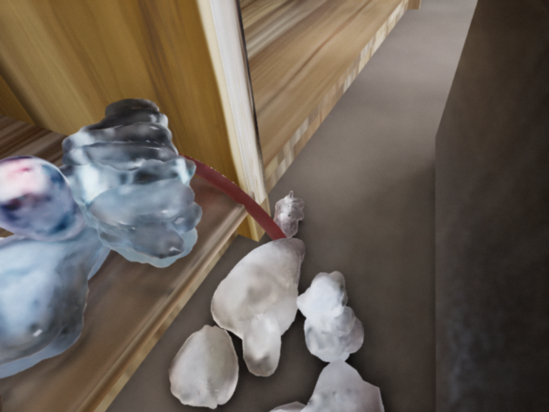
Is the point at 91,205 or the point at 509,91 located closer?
the point at 509,91

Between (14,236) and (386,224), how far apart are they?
35.8cm

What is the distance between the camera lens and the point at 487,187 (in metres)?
0.198

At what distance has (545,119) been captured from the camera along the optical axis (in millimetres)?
141

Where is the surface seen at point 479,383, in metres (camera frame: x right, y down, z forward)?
(0.101, 0.087, 0.162)

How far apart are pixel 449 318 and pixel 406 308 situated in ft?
0.308

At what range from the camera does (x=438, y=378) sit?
230 millimetres

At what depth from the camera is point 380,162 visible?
0.472 m

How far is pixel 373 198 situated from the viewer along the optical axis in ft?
1.394

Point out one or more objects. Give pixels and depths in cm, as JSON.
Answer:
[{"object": "translucent lumpy mass", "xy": [107, 203], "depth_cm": 22.4}]

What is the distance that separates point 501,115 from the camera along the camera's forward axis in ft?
0.643

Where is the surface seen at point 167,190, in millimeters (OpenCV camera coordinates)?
(-78, -11, 239)

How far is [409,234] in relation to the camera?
1.245ft

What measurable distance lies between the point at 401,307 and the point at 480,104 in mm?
192

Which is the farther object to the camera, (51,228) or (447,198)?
(447,198)

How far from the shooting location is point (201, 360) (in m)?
0.266

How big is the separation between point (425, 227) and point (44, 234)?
1.223 feet
